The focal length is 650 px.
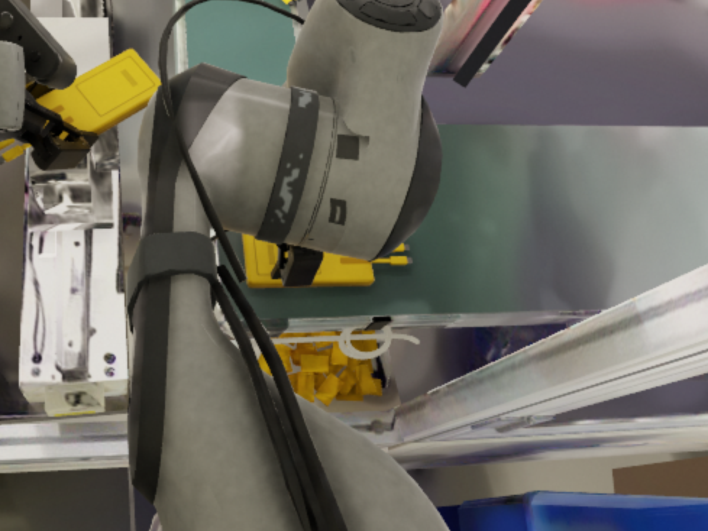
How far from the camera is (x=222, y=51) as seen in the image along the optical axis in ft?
2.669

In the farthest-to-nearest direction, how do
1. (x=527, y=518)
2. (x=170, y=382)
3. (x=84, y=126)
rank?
1. (x=527, y=518)
2. (x=84, y=126)
3. (x=170, y=382)

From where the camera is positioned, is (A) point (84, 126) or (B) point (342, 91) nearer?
(B) point (342, 91)

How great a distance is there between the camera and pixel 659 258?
0.910 meters

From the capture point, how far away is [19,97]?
418 mm

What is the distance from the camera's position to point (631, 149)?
0.971 metres

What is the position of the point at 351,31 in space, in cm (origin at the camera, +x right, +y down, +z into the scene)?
(-0.3, -13.6, 37.2)

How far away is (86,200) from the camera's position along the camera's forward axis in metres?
0.696

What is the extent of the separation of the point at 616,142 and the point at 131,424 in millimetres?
857

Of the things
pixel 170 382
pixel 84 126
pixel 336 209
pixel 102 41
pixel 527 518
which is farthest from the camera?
pixel 527 518

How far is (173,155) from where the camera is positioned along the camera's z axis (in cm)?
33.8

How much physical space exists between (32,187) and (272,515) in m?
0.615

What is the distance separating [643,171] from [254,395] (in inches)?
32.60

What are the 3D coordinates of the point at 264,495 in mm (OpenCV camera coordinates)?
(-34, 81, 242)

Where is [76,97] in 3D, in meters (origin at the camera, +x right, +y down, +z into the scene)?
(-0.287, -0.172, 0.615)

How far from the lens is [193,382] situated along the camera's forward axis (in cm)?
26.7

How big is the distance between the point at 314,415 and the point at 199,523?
0.059 metres

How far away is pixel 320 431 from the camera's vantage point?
0.264 meters

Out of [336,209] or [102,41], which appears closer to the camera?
[336,209]

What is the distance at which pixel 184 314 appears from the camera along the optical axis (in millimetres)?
287

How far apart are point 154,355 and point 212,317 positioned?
33 millimetres

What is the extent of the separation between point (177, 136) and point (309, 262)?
261 millimetres

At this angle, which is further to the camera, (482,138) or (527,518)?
(527,518)
